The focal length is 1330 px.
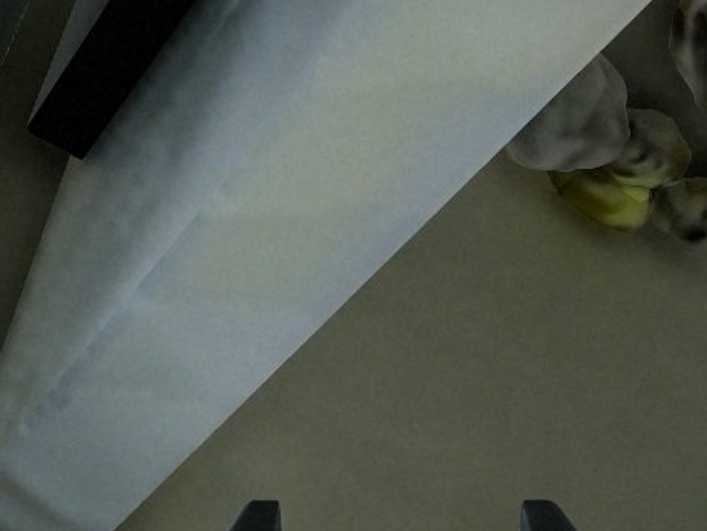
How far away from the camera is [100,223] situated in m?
0.192

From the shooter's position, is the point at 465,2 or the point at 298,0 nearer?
the point at 465,2

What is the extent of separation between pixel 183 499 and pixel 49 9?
4.12 inches

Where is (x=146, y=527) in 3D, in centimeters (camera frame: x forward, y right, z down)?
(21.5, -3.3, 4.2)

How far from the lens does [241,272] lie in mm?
151

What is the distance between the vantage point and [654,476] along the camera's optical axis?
29.4cm

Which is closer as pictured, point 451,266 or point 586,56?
point 586,56

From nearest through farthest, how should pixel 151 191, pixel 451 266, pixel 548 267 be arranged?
1. pixel 151 191
2. pixel 451 266
3. pixel 548 267

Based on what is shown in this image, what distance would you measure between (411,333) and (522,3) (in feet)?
0.515

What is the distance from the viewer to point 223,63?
0.552 feet

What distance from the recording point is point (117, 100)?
0.222 m

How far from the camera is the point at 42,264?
0.721 ft

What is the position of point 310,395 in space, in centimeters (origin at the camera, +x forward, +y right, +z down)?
(25.0, -0.8, 2.4)

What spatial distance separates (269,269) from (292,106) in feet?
0.079

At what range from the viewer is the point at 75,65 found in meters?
0.217

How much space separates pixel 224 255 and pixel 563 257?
18.2 centimetres

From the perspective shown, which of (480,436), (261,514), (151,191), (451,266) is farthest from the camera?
(451,266)

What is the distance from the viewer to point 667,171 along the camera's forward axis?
32.1cm

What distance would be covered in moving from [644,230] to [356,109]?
0.744 ft

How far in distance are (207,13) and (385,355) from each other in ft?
0.315

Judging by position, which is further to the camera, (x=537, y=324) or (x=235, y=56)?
(x=537, y=324)

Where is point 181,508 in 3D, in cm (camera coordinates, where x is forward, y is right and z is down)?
(22.0, -2.8, 4.0)

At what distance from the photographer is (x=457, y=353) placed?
27.9cm
